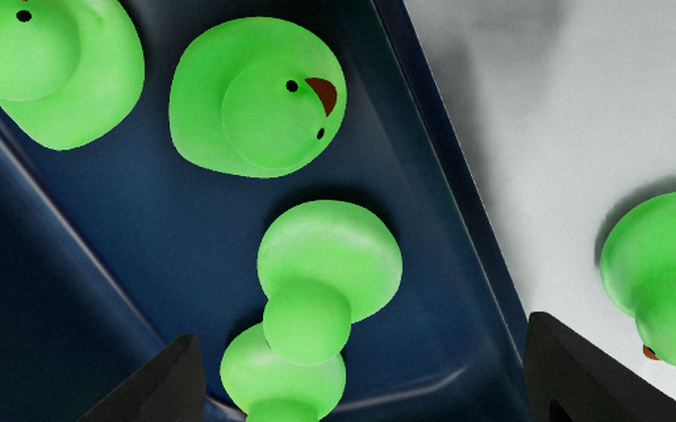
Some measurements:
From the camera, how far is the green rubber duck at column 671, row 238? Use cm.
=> Somewhere near 18.4 cm.
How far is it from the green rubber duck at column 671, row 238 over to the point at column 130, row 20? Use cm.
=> I get 17.3 cm.
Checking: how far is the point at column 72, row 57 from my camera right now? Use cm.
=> Roughly 15.3 cm.
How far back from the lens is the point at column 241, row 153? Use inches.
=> Roughly 6.0 in from the viewpoint.
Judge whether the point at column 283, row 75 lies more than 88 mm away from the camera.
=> Yes
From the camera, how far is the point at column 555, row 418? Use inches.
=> It's about 3.9 in away.
